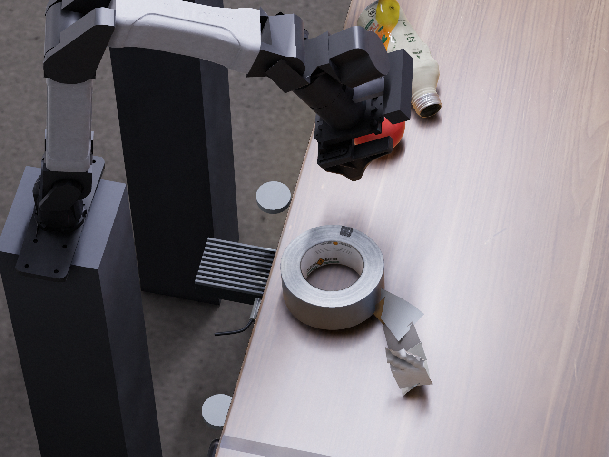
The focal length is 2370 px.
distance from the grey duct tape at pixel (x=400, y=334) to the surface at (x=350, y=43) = 0.40 meters.
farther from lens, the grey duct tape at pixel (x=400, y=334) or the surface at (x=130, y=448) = The surface at (x=130, y=448).
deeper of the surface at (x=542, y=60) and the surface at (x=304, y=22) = The surface at (x=304, y=22).
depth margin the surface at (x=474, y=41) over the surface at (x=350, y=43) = 0.45 meters.
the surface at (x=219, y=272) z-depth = 3.70 meters.
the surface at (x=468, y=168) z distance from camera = 3.17 meters.
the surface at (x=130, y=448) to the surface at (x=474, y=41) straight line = 0.80 meters.
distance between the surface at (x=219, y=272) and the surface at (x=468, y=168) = 0.65 meters.
